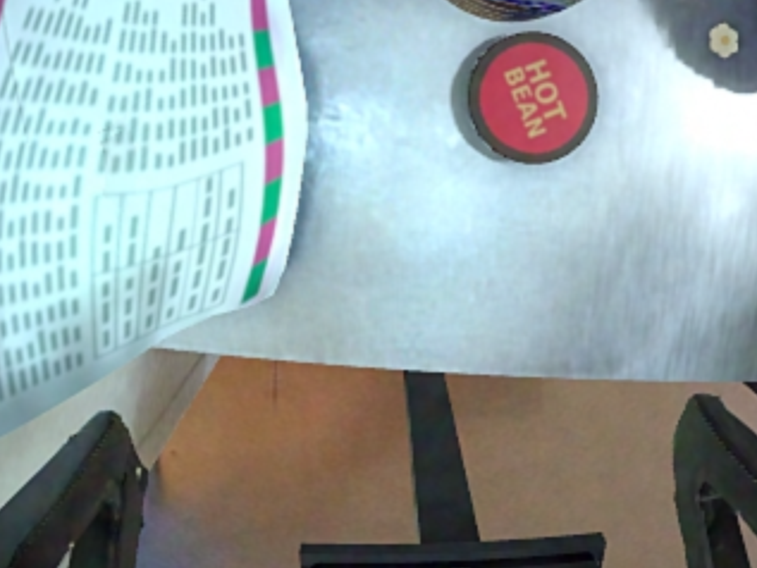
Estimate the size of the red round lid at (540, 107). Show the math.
Real size ~ 7.1 cm
Opposite edges: (484, 51), (579, 145)
Apparent size = sqrt((579 - 484)**2 + (145 - 51)**2) = 134 px
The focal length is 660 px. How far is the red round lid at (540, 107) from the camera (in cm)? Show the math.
Depth = focal length * real size / apparent size = 660 * 7.1 / 134 = 35.0 cm
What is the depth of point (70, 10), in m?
0.196
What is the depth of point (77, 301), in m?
0.214
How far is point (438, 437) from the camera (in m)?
0.602
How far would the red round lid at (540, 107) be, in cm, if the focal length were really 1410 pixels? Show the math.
Depth = focal length * real size / apparent size = 1410 * 7.1 / 134 = 74.7 cm
